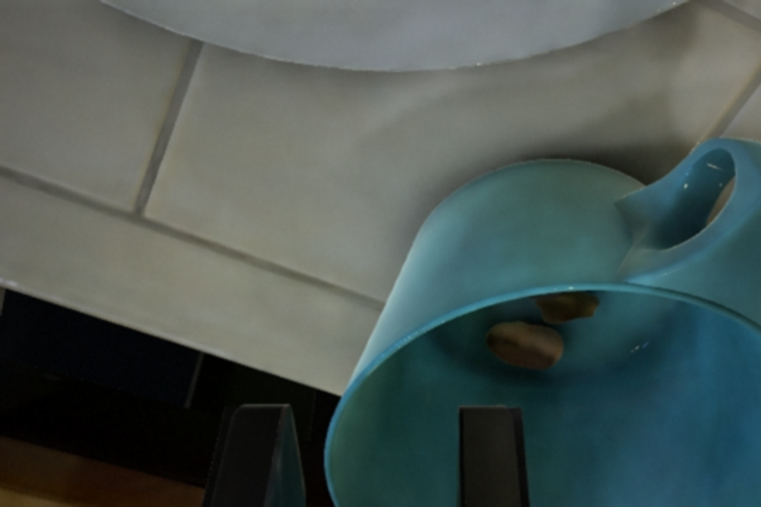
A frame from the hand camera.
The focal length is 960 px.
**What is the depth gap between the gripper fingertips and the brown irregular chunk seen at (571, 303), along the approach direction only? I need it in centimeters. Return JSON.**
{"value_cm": 9.5}

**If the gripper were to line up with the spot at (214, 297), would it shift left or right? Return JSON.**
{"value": "left"}

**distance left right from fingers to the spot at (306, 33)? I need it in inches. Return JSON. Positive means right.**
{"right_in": -0.7}

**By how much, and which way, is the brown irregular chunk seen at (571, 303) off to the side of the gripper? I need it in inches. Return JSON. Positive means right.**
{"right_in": 1.5}

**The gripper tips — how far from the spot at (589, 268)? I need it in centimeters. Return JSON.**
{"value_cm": 6.1}

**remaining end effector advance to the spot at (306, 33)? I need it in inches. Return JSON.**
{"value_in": 3.4}

